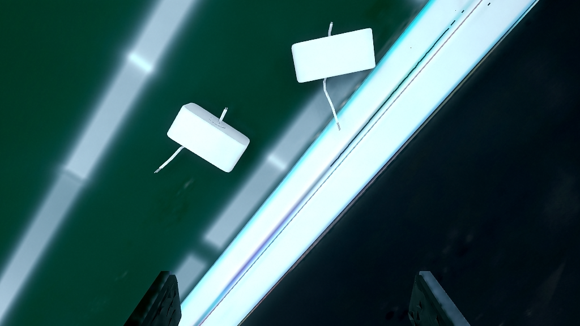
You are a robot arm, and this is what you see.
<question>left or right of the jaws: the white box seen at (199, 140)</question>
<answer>left</answer>
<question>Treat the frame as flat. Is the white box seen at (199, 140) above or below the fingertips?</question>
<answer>above</answer>
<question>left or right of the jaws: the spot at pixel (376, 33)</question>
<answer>right</answer>
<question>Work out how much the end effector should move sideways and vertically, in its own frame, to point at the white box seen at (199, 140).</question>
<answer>0.049 m left and 0.053 m up</answer>
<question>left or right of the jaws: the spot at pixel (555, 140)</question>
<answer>right</answer>
